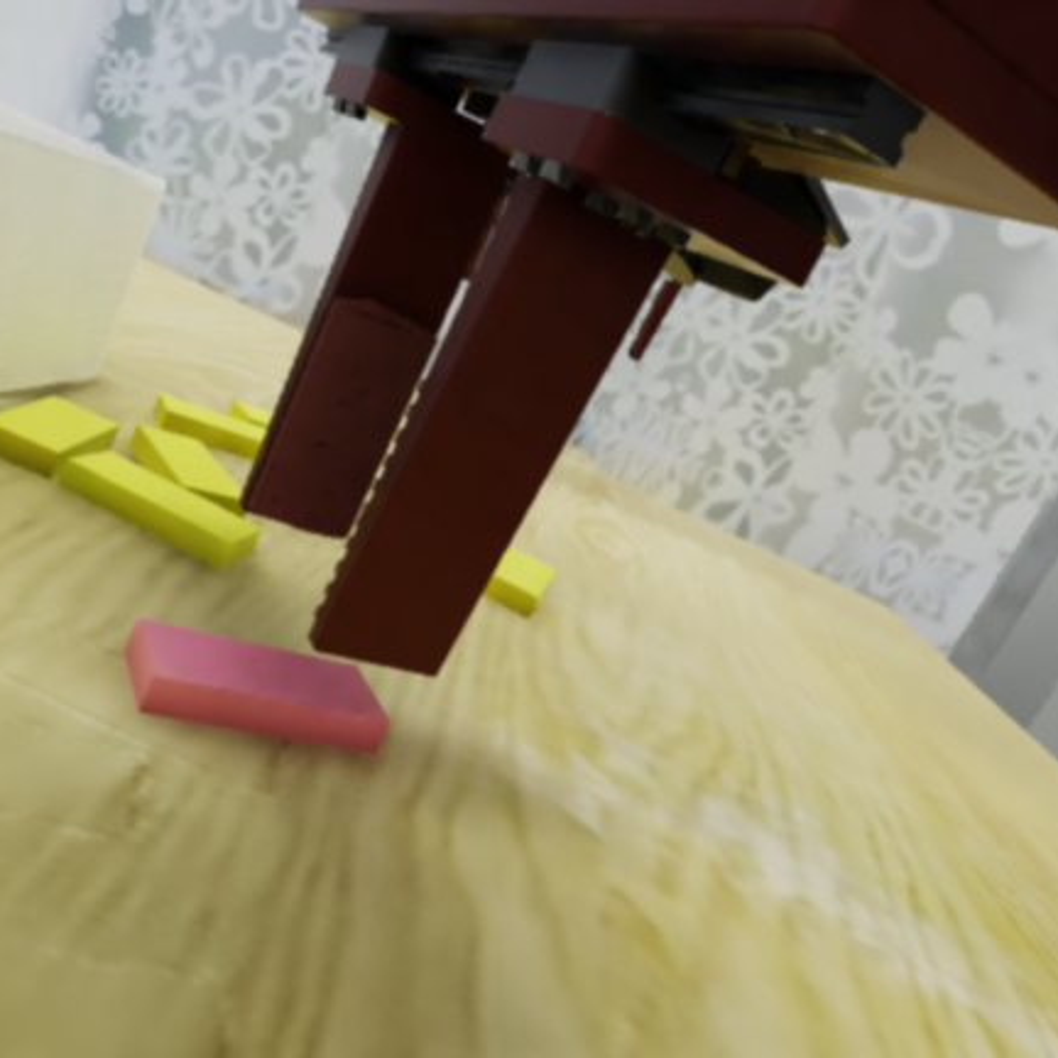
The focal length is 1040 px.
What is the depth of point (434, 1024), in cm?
13.1
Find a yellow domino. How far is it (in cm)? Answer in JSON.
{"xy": [15, 429], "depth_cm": 24.9}
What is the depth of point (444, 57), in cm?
16.3
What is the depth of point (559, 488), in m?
0.563
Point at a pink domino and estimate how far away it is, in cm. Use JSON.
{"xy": [170, 662], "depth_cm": 17.4}
